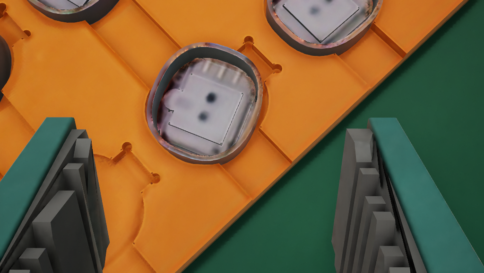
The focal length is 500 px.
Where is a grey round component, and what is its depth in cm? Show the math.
Pixel: (199, 112)
Endpoints: (154, 82), (256, 125)
Apparent span = sqrt((256 - 154)^2 + (125 - 82)^2) = 111 px
Physical span: about 2.6 cm
Depth = focal length * physical span / apparent span = 500 * 2.6 / 111 = 11.7 cm
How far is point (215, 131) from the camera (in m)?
0.12
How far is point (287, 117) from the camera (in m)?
0.12
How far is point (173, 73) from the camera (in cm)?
12.6
